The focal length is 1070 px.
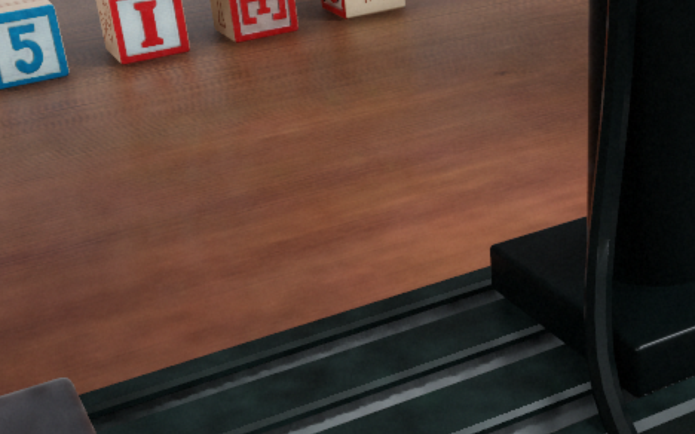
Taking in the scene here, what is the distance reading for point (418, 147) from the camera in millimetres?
331

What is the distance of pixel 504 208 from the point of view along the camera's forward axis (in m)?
0.28

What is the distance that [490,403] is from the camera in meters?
0.17

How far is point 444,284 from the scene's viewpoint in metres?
0.21

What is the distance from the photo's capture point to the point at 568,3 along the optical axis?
47.5 centimetres

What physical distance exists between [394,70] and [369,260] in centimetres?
15.9

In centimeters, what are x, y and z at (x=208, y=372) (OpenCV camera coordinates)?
(-2.4, 2.7, 18.8)

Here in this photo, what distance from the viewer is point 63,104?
0.41 meters

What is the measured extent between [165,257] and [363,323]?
9.5cm

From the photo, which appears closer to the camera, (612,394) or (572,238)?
(612,394)

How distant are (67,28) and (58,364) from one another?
12.66 inches

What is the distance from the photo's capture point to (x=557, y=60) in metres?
0.40

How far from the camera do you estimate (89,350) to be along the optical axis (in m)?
0.24

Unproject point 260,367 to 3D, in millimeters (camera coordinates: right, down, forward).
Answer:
(-16, 27, 194)

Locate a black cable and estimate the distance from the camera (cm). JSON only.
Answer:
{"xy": [600, 370], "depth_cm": 16.1}

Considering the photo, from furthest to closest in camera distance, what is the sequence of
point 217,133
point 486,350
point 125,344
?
point 217,133
point 125,344
point 486,350

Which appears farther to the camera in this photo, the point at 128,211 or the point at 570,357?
the point at 128,211

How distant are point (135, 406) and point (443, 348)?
0.177 ft
